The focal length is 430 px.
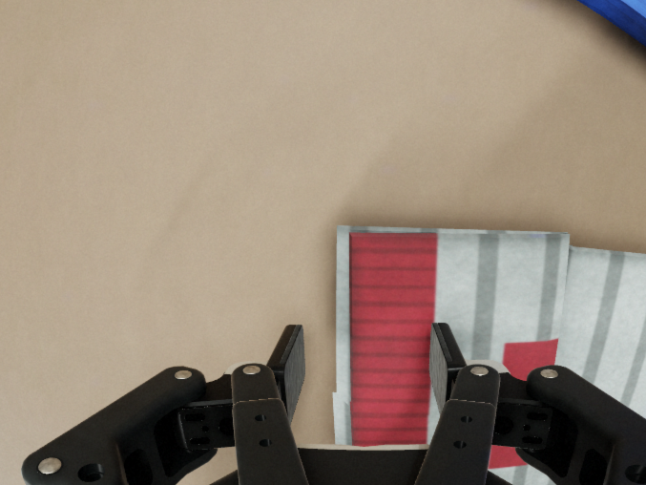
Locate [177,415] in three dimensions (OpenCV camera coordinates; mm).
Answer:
(-40, 47, 107)

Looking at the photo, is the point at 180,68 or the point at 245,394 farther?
the point at 180,68

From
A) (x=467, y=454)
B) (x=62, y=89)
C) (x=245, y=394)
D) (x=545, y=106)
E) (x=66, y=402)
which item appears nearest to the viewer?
(x=467, y=454)

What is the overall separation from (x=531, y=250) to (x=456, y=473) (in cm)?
10.6

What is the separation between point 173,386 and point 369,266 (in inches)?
3.25

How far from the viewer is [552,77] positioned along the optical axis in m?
0.148

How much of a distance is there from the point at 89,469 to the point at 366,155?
13.8 centimetres

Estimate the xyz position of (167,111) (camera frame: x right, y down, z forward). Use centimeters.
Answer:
(-6.6, -5.4, 16.8)

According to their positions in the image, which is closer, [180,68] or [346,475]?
[346,475]

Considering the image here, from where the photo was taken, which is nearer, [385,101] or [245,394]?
[245,394]

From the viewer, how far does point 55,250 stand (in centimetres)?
18.6

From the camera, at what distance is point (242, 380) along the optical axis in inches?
4.28

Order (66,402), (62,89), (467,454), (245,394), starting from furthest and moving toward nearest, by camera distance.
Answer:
(66,402)
(62,89)
(245,394)
(467,454)

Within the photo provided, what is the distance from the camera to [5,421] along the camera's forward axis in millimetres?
217

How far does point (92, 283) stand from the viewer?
18.7 centimetres

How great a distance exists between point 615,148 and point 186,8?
194 mm

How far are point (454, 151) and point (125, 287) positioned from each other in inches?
6.12

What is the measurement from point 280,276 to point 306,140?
0.182 feet

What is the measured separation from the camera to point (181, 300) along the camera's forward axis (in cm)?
18.3

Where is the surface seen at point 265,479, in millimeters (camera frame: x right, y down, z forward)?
(-11, 40, 66)

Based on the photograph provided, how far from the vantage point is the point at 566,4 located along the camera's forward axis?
0.141 meters

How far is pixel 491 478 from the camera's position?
0.228 feet

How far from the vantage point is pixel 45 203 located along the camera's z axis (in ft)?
0.599
